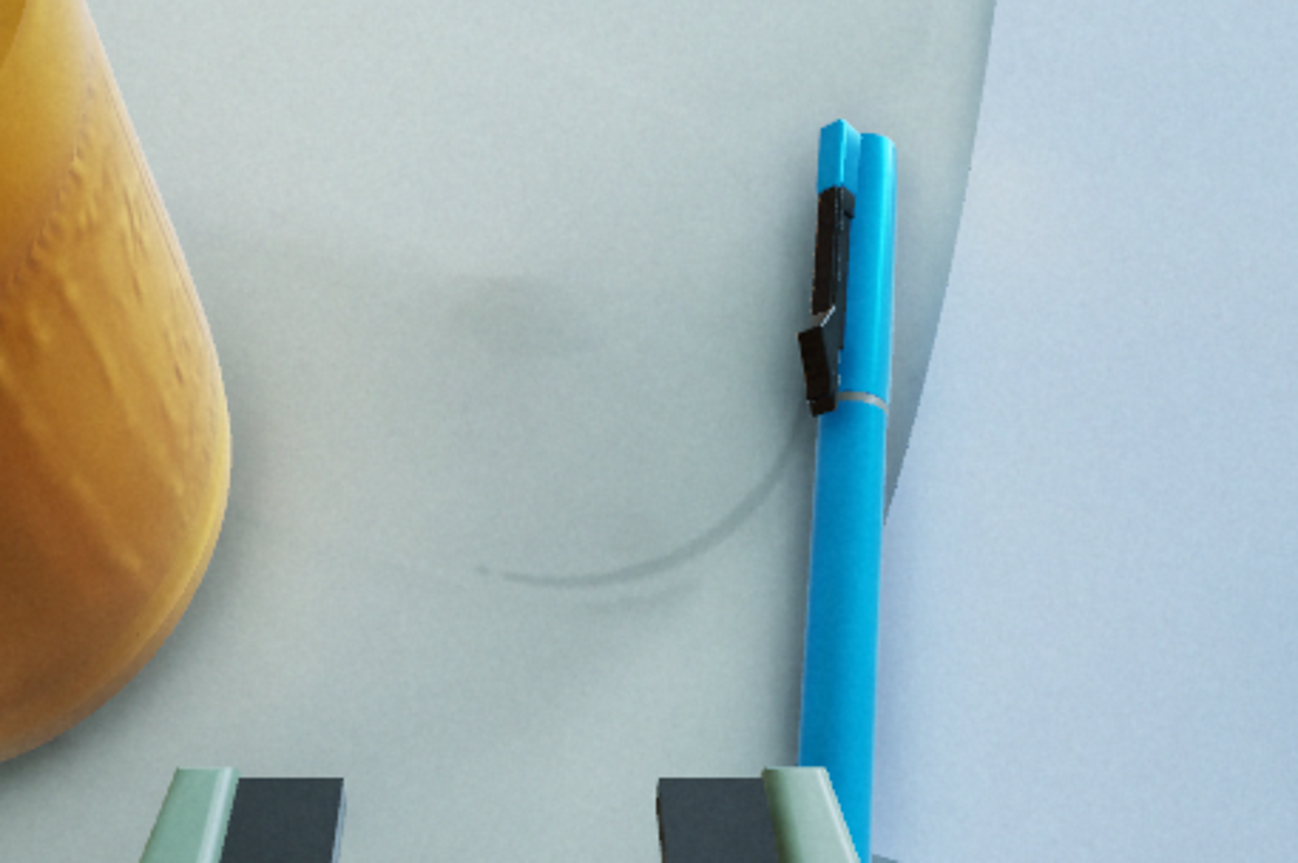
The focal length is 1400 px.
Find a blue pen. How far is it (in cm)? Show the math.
Pixel: (839, 660)
Endpoints: (804, 635), (877, 637)
Size in pixels = sqrt((877 - 804)**2 + (637 - 635)**2) = 73 px
Physical size ~ 1.1 cm
Depth = focal length * physical size / size in pixels = 1400 * 1.1 / 73 = 21.1 cm
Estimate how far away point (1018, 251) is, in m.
0.251
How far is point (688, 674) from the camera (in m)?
0.217
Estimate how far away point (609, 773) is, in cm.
20.9
